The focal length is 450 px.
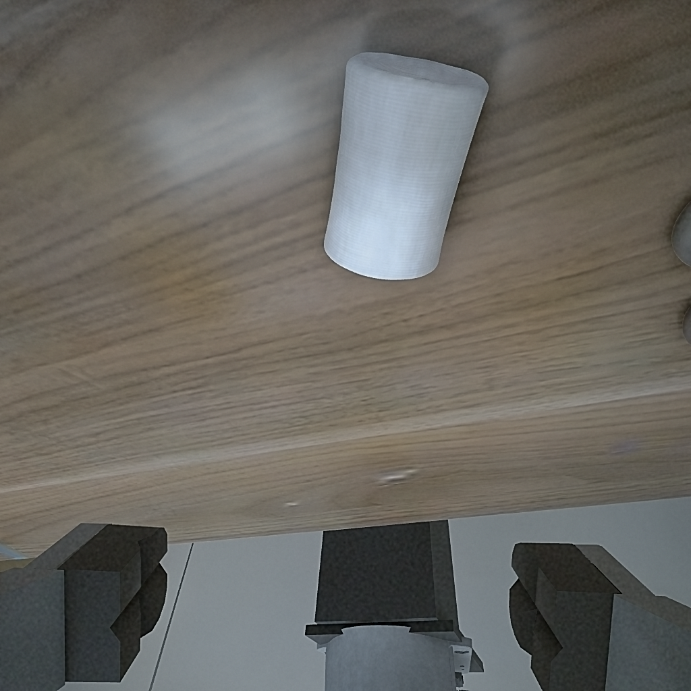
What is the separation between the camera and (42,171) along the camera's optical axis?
14.5 centimetres

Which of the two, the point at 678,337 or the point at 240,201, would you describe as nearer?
the point at 240,201

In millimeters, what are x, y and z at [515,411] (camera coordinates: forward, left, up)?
(218, -82, -32)

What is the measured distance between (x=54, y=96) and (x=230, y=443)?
17.8cm

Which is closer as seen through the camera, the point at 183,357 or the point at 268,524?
the point at 183,357

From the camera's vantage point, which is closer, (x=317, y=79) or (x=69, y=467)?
(x=317, y=79)

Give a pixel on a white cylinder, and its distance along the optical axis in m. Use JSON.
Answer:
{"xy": [377, 233], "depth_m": 0.125}

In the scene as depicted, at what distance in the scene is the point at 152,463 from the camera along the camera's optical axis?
27.5 centimetres

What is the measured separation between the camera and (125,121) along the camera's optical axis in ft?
0.43

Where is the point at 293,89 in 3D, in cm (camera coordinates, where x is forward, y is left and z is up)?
(12.4, 1.4, 7.1)

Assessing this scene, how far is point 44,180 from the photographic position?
0.484 feet

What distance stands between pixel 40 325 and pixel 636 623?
0.22 m

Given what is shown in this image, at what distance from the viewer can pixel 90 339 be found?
0.20m

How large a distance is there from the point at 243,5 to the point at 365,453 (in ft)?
0.68

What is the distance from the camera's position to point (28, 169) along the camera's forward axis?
0.476ft

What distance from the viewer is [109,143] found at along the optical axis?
138 millimetres

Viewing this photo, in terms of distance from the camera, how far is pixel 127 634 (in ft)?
0.23
